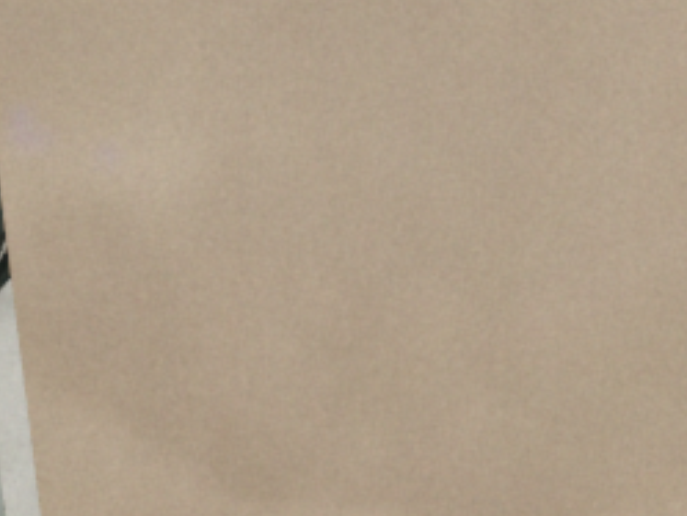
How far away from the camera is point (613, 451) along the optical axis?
0.544ft

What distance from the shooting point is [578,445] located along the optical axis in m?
0.166

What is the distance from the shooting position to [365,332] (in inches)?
6.47

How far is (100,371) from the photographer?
0.170 m

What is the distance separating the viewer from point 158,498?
6.90 inches

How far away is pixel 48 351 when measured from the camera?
0.170 meters

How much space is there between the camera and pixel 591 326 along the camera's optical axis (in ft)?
0.527

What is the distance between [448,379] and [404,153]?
0.112 ft

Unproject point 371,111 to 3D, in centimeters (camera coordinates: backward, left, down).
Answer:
(-15.5, -0.4, -2.0)

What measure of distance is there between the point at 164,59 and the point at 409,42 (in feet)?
0.108

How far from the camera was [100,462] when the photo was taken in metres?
0.174

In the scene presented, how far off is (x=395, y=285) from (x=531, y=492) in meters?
0.038

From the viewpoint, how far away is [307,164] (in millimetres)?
158

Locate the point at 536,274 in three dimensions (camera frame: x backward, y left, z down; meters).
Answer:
(-0.159, -0.028, 0.002)

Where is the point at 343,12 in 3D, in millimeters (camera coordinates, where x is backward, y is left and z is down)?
(-152, 0, -32)
